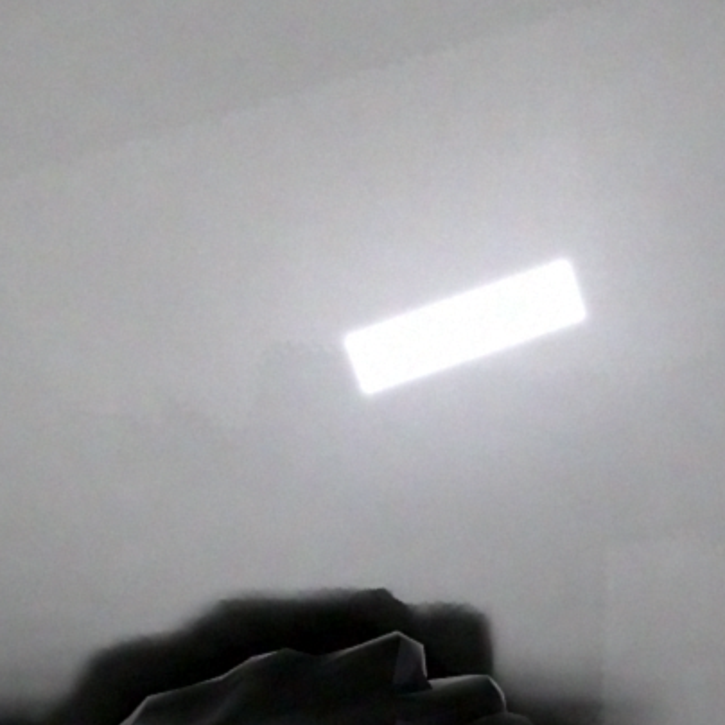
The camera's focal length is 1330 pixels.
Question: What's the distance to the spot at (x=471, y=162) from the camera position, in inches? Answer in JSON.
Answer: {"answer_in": 4.0}

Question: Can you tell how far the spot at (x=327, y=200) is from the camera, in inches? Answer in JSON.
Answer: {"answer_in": 4.0}

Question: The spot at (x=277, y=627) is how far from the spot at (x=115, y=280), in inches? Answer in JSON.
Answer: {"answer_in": 1.3}

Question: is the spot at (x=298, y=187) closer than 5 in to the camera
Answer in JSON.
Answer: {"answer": true}

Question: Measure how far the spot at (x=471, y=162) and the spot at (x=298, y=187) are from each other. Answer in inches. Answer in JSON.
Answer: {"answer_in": 0.5}

